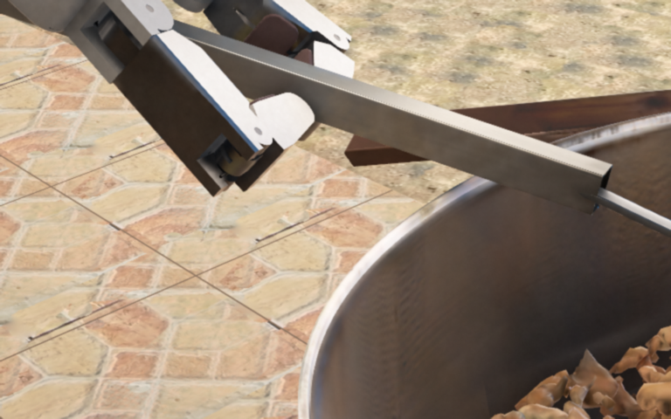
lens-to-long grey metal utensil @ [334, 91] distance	35.6in
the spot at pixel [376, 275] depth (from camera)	33.1in
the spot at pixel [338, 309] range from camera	31.6in
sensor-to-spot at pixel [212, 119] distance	33.4in
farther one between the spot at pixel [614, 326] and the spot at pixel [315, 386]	the spot at pixel [614, 326]
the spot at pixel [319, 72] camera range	36.1in
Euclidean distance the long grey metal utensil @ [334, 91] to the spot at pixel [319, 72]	0.8in
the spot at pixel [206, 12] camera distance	38.4in
